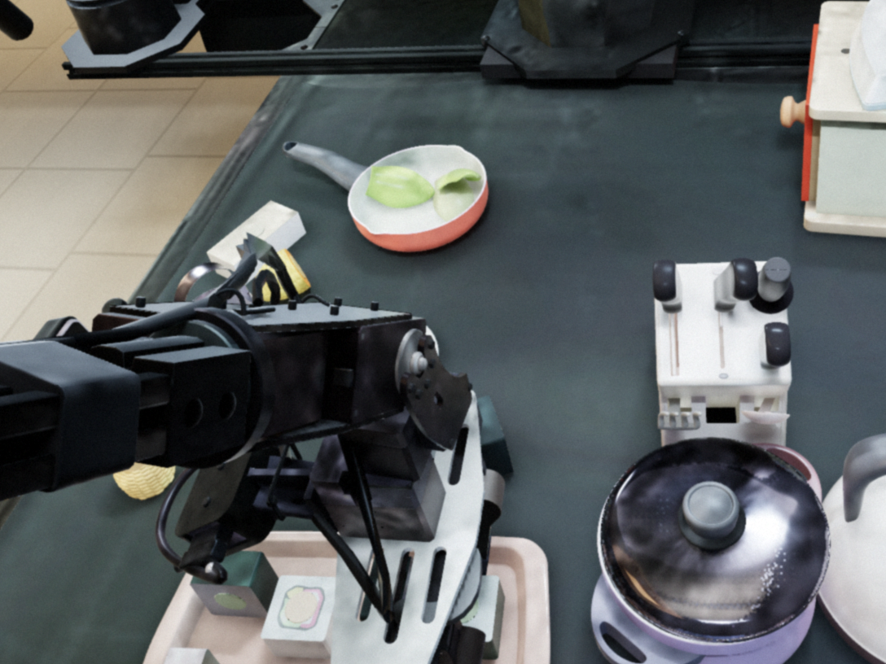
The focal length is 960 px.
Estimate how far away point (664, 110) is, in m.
0.869
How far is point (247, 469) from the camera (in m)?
0.445
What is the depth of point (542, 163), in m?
0.836
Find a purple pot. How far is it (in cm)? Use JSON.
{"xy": [643, 637], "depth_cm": 46.4}
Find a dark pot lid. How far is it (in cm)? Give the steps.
Location: (758, 526)
Edges: (600, 539), (830, 539)
Size in pixels = 830 - 600 = 230 px
True size ~ 11.2 cm
Depth = focal length * true size / size in pixels = 960 * 11.2 / 230 = 46.7 cm
